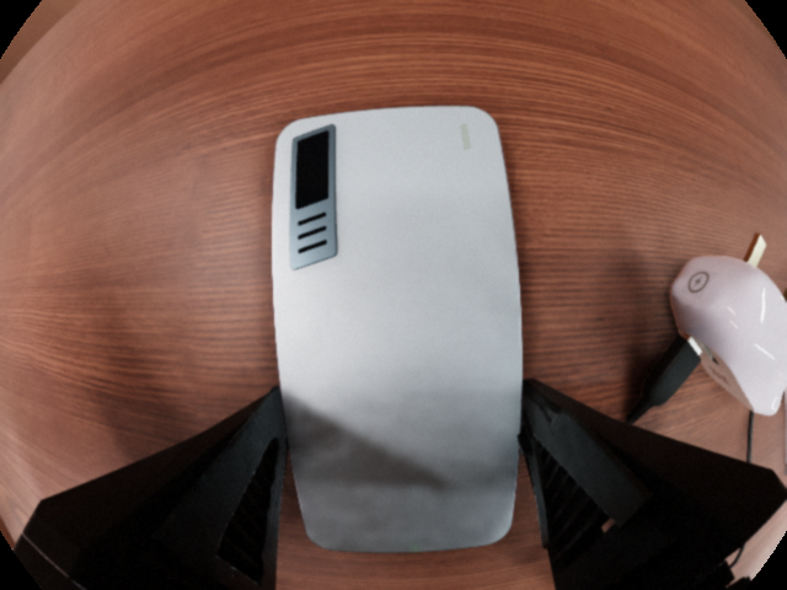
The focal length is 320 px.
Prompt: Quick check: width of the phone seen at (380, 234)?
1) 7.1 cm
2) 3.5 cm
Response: 1

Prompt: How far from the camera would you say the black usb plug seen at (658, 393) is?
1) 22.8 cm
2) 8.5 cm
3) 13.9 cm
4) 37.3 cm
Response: 2

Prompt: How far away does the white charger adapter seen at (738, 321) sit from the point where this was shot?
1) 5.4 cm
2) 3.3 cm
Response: 1

